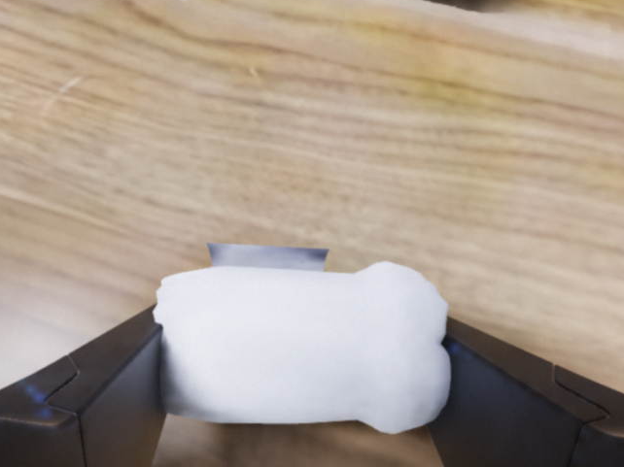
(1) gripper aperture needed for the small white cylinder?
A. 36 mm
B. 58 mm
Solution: A. 36 mm
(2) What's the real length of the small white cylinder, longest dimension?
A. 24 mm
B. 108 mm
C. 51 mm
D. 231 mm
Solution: C. 51 mm
